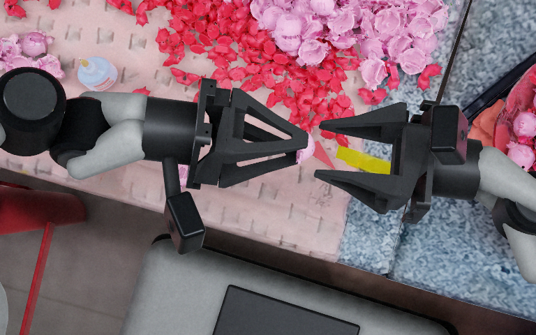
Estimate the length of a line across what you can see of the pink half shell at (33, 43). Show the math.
True span ≈ 3.2 cm
Opposite edges: (27, 54), (42, 30)
Apparent span = sqrt((42 - 27)^2 + (54 - 30)^2) = 28 px
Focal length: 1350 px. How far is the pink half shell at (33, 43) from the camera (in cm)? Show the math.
Depth = focal length * true span / apparent span = 1350 * 3.2 / 28 = 154.3 cm
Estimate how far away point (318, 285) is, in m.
1.97
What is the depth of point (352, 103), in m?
1.43
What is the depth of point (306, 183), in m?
1.44
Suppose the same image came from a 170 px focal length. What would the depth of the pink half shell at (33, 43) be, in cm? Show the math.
Depth = focal length * true span / apparent span = 170 * 3.2 / 28 = 19.4 cm
